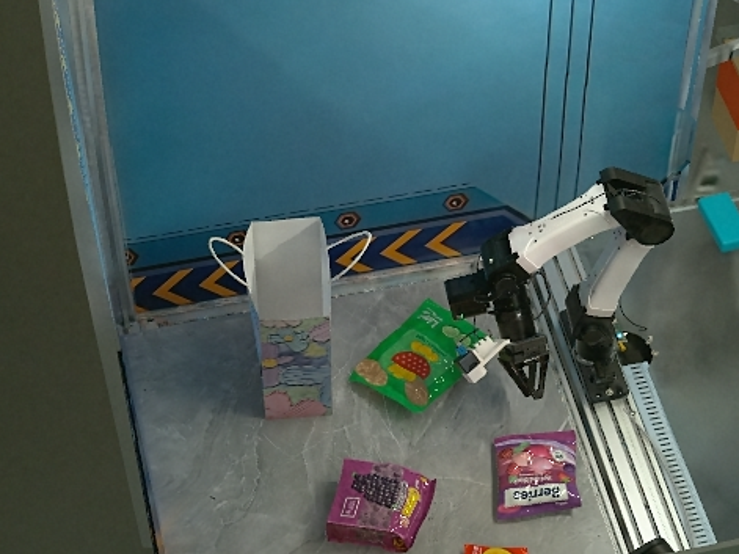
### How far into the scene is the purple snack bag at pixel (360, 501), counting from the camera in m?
Approx. 3.32 m.

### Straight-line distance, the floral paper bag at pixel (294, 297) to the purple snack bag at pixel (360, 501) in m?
Approx. 0.44 m.

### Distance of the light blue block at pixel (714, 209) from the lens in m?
Approx. 3.76 m.

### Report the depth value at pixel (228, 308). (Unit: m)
Approx. 3.72 m.

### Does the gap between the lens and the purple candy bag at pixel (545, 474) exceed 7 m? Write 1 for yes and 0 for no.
0

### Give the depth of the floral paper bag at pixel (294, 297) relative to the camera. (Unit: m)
Approx. 3.59 m.

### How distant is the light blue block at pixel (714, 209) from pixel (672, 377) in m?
Approx. 0.38 m.

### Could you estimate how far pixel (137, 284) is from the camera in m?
Approx. 3.66 m.

